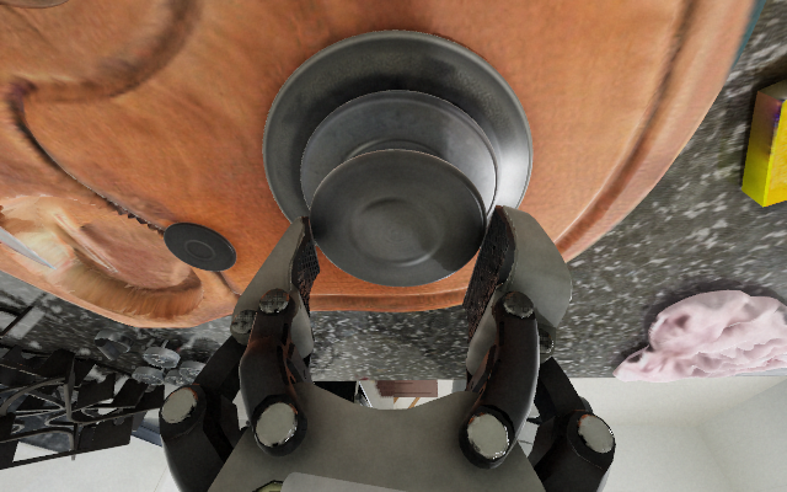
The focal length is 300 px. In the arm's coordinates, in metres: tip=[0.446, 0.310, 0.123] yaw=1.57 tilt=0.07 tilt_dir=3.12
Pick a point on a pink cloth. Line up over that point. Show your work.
Pink cloth: pixel (737, 333)
Spot straight below the gripper: (399, 186)
Offset right in the picture ~ 0.336 m
Offset up in the picture ~ -0.183 m
Picture right, in the arm's axes = (cos(yaw), sin(yaw)) = (cos(1.57), sin(1.57)) = (0.001, 1.000)
Picture up, in the arm's axes = (-sin(yaw), cos(yaw)) = (-1.000, 0.001)
Move = offset right * picture right + offset up * picture up = 0.336 * (0.001, 1.000) + (-0.183) * (-1.000, 0.001) = (0.183, 0.336) m
Goal = tip + move = (0.446, 0.310) + (0.183, 0.336) = (0.629, 0.646) m
Distance to move = sqrt(0.183**2 + 0.336**2) = 0.383 m
Lined up already (within 0.02 m)? 0.383 >= 0.02, so no
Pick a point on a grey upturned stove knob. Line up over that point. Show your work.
Grey upturned stove knob: pixel (160, 353)
Spot straight below the gripper: (399, 186)
Offset right in the picture ~ -0.307 m
Offset up in the picture ~ -0.297 m
Picture right, in the arm's axes = (cos(yaw), sin(yaw)) = (cos(1.57), sin(1.57)) = (0.001, 1.000)
Picture up, in the arm's axes = (-sin(yaw), cos(yaw)) = (-1.000, 0.001)
Move = offset right * picture right + offset up * picture up = -0.307 * (0.001, 1.000) + (-0.297) * (-1.000, 0.001) = (0.297, -0.307) m
Goal = tip + move = (0.446, 0.310) + (0.297, -0.307) = (0.743, 0.003) m
Distance to move = sqrt(0.297**2 + (-0.307)**2) = 0.427 m
Lined up already (within 0.02 m)? 0.427 >= 0.02, so no
